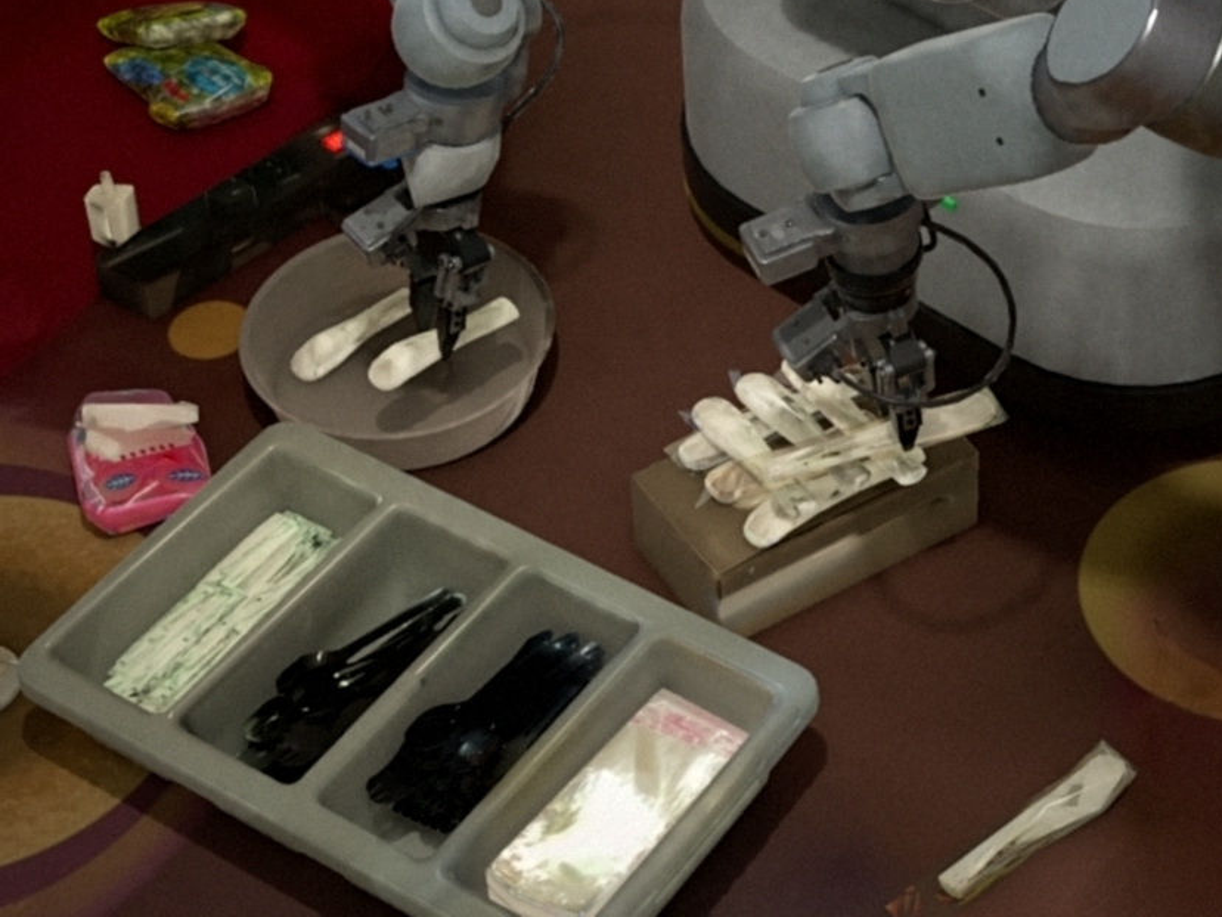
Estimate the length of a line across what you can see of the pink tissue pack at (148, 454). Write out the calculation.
Real size ≈ 10.2 cm
Endpoints: (74, 469), (201, 444)
Apparent size = √((201 - 74)² + (469 - 444)²) = 129 px
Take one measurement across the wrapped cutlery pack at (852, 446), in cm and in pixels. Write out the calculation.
Real size ≈ 22.5 cm
Endpoints: (712, 489), (998, 403)
Apparent size = √((998 - 712)² + (489 - 403)²) = 299 px
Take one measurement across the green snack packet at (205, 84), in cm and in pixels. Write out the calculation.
Real size ≈ 12.5 cm
Endpoints: (134, 90), (271, 80)
Apparent size = √((271 - 134)² + (90 - 80)²) = 137 px
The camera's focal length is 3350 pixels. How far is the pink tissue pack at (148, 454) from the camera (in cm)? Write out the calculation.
Depth = focal length · real size / apparent size = 3350 · 10.2 / 129 = 264.9 cm
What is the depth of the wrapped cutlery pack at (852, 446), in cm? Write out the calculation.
Depth = focal length · real size / apparent size = 3350 · 22.5 / 299 = 252.1 cm
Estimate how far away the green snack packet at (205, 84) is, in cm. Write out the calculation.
Depth = focal length · real size / apparent size = 3350 · 12.5 / 137 = 305.7 cm
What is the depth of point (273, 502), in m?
2.58
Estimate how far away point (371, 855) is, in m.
2.25
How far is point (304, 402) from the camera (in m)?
2.72
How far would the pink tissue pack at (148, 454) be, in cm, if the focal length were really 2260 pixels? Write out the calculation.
Depth = focal length · real size / apparent size = 2260 · 10.2 / 129 = 178.7 cm
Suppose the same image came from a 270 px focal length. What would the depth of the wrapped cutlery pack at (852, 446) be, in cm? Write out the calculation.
Depth = focal length · real size / apparent size = 270 · 22.5 / 299 = 20.3 cm
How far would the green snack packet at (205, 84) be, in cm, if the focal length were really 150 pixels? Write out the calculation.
Depth = focal length · real size / apparent size = 150 · 12.5 / 137 = 13.7 cm
